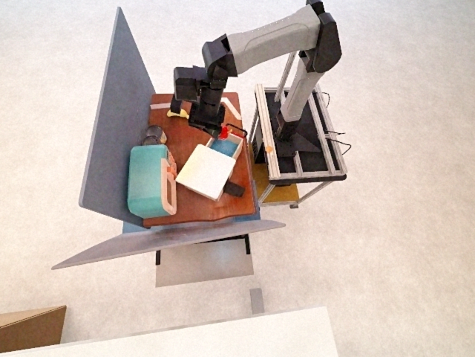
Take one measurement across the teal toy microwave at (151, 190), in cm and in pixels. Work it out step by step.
Actual size ≈ 23.2 cm
Edges: (151, 217), (153, 145)
Size in the image = √((153 − 151)² + (217 − 145)²) = 72 px
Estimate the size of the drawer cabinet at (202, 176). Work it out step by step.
Actual size ≈ 16.6 cm
Edges: (195, 192), (216, 150)
Size in the image = √((216 − 195)² + (192 − 150)²) = 47 px
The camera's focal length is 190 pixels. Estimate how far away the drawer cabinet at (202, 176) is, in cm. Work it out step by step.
Distance from the camera = focal length × actual size / size in the image = 190 × 16.6 / 47 = 67.1 cm
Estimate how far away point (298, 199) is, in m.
1.22
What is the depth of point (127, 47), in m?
0.66
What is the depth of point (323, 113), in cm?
88.6
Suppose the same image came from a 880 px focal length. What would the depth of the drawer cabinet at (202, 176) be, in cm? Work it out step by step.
Distance from the camera = focal length × actual size / size in the image = 880 × 16.6 / 47 = 310.8 cm
